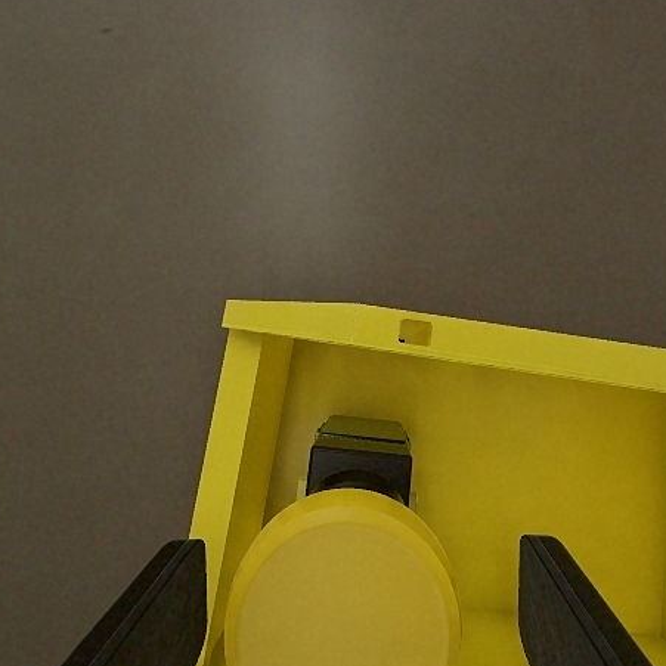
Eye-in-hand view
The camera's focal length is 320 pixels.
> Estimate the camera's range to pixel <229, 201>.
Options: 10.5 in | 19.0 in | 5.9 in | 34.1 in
5.9 in
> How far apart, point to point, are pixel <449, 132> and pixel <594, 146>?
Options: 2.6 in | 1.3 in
2.6 in
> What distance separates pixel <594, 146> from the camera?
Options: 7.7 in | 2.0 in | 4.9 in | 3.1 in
4.9 in
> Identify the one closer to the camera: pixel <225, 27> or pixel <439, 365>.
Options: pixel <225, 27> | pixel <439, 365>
pixel <439, 365>
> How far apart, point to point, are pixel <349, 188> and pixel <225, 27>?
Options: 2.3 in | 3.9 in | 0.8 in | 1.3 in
3.9 in
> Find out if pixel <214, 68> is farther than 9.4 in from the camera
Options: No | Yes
No
